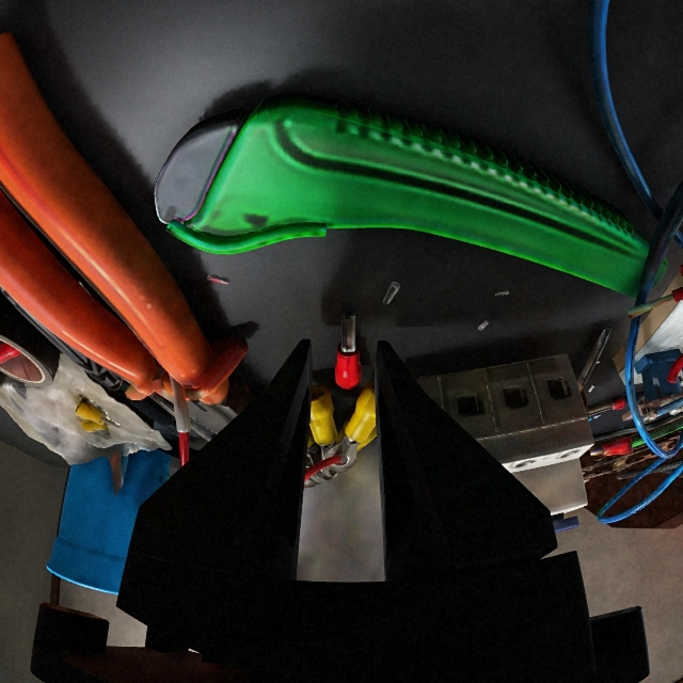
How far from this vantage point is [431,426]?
6.6cm

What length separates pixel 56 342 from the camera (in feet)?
0.36

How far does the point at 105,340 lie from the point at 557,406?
166 mm

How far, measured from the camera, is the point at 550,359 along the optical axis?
0.400 feet

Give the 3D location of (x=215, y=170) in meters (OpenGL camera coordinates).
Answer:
(-0.026, 0.035, -0.061)

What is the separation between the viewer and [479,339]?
0.13 m

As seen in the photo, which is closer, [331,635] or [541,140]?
[331,635]

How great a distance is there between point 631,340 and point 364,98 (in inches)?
4.60

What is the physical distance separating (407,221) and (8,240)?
0.364 feet

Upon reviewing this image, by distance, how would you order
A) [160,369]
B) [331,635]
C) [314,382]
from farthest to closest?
1. [314,382]
2. [160,369]
3. [331,635]

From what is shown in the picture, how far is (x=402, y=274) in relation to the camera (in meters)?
0.10

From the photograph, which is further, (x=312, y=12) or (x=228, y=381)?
(x=228, y=381)

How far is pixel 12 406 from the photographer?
0.16m

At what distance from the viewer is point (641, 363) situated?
0.13 meters

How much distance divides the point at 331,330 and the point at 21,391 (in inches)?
7.85

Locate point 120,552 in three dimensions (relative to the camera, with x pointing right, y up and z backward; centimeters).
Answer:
(-16.1, -15.3, -18.2)

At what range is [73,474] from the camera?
202 mm
